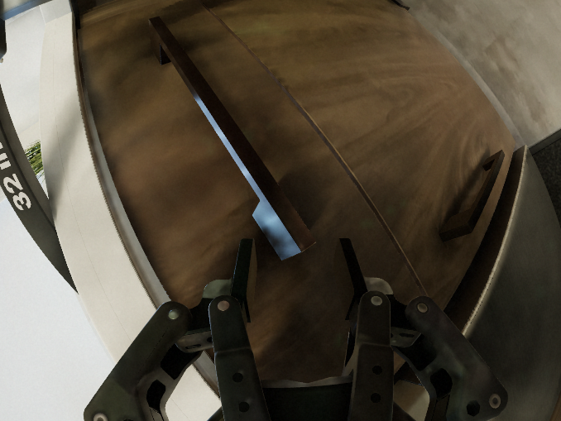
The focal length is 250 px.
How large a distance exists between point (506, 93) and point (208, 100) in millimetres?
757

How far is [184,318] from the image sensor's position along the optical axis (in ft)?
0.253

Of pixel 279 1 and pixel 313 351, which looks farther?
pixel 279 1

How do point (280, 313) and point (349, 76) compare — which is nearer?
point (280, 313)

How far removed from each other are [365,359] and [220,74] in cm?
21.2

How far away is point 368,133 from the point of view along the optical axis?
20.7 cm

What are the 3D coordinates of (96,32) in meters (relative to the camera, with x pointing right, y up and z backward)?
(-0.196, 0.191, -0.163)

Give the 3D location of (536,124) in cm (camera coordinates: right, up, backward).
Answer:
(68.2, 23.0, -37.6)

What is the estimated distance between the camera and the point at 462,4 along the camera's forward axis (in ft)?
1.216

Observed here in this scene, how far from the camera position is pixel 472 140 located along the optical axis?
285 mm

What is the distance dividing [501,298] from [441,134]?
202 mm

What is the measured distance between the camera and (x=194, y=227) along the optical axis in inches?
5.46

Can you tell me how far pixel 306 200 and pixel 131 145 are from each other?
4.95 inches

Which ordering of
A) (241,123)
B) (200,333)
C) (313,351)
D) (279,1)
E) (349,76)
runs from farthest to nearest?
(279,1) > (349,76) > (241,123) > (313,351) > (200,333)

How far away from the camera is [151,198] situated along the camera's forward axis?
5.35 inches

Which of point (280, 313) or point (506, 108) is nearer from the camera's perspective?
point (280, 313)

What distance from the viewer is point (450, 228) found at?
0.605 feet

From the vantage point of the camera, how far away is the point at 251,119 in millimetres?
174

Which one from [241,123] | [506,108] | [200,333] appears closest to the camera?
[200,333]

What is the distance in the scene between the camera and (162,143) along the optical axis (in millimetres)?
149

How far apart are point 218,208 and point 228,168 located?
0.094ft

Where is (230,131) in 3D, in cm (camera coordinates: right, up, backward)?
(-2.7, 4.2, -12.7)

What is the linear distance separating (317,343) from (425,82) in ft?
1.216
